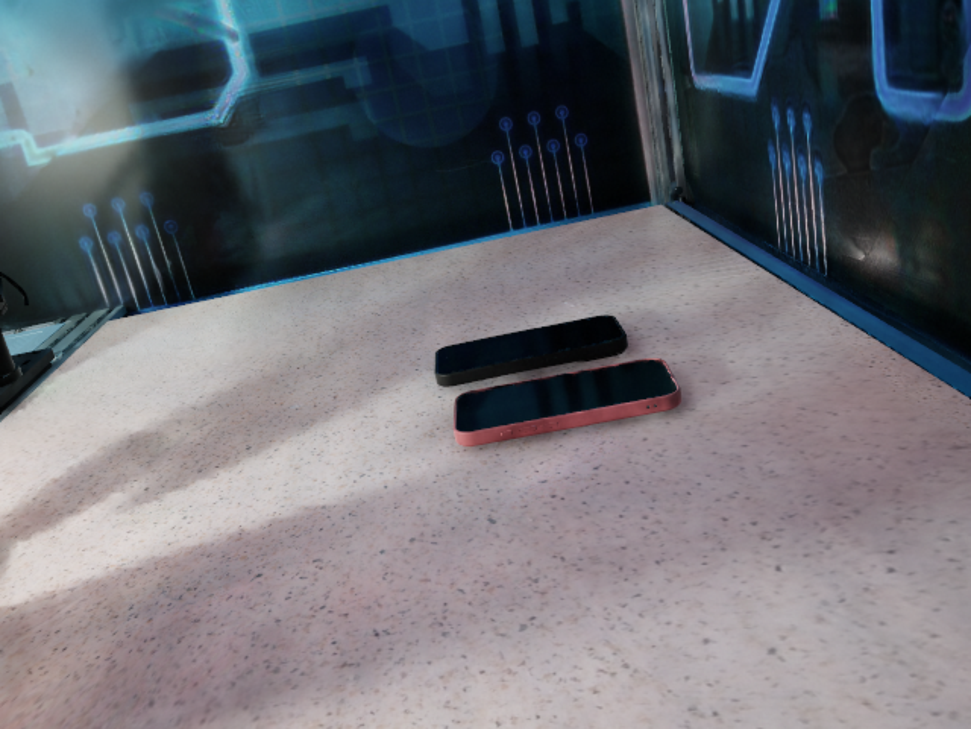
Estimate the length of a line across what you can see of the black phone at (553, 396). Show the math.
Real size ≈ 14.5 cm
Endpoints: (456, 415), (670, 375)
Apparent size = √((670 - 456)² + (415 - 375)²) = 218 px
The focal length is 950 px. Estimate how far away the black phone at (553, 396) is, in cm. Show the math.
Depth = focal length · real size / apparent size = 950 · 14.5 / 218 = 63.2 cm
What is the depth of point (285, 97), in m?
1.175
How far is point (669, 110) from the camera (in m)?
1.178
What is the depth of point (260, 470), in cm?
64.5
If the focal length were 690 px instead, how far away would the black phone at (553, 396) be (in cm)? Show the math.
Depth = focal length · real size / apparent size = 690 · 14.5 / 218 = 45.9 cm
